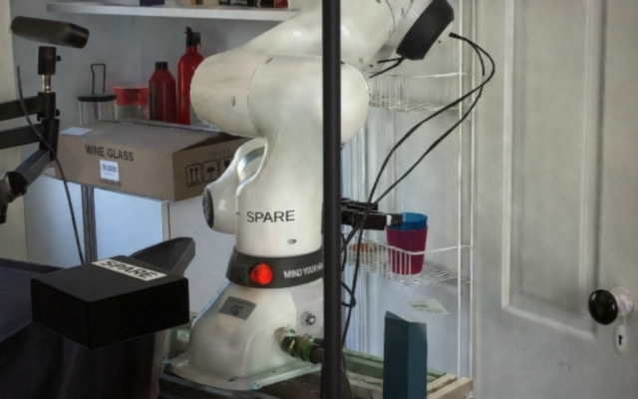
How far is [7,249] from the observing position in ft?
6.45

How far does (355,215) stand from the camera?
213.1cm

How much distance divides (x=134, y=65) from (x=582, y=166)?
1.82 metres

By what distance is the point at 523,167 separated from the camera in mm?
2091

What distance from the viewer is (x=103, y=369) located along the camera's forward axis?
153.3 centimetres

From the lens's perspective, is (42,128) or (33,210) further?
(33,210)

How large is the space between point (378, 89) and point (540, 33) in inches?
17.57

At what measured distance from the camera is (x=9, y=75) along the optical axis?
1.93 m

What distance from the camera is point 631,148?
1.89 metres

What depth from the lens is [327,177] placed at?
1.22 meters

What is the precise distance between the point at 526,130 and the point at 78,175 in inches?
54.87

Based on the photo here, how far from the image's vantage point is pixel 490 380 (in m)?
2.23

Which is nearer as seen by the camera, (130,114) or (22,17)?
(22,17)

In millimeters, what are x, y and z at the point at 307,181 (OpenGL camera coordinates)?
(-14, 23, -1551)

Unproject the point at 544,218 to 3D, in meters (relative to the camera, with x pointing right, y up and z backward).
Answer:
(0.370, -0.032, -2.067)

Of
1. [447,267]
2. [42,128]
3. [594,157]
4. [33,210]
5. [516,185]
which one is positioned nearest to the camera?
[42,128]

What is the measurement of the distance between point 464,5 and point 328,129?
1016mm

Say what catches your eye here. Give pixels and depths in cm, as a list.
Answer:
- black box (83, 300): 124.4 cm
- coffee press (102, 101): 331.8 cm
